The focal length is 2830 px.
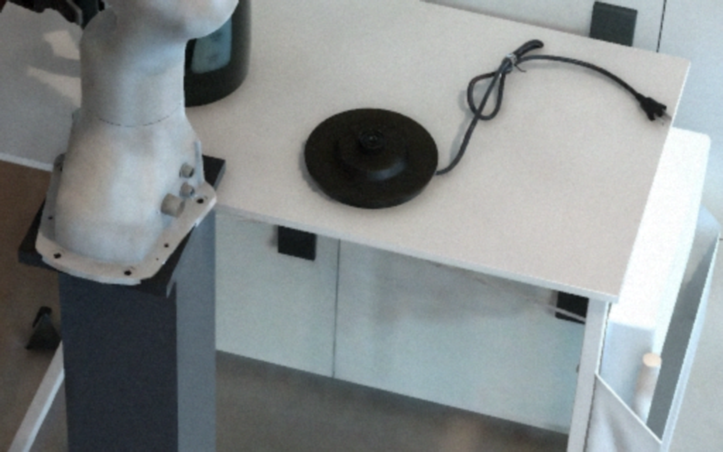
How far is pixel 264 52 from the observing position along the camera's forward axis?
10.886ft

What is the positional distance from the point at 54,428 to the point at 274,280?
0.371 m

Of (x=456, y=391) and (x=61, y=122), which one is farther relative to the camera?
(x=456, y=391)

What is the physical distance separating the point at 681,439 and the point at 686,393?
0.095 m

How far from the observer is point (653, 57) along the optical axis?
3338mm

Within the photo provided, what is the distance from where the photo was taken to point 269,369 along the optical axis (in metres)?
3.974

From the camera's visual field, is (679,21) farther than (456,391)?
No

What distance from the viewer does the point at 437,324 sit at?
3798 mm

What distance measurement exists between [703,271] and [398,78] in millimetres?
504

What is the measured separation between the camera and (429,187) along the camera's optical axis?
3.173 m

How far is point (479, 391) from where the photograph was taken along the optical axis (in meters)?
3.870

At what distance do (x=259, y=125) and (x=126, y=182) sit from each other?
26.2 centimetres

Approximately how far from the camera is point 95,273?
3.034 m

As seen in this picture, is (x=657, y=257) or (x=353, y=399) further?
(x=353, y=399)

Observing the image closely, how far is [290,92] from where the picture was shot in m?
3.272

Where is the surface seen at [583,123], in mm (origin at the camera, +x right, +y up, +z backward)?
(256, 118, -3254)

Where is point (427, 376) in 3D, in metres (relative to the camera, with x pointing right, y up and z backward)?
(0.090, -0.206, -3.878)

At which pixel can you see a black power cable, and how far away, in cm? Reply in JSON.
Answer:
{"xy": [654, 113], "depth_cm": 325.4}
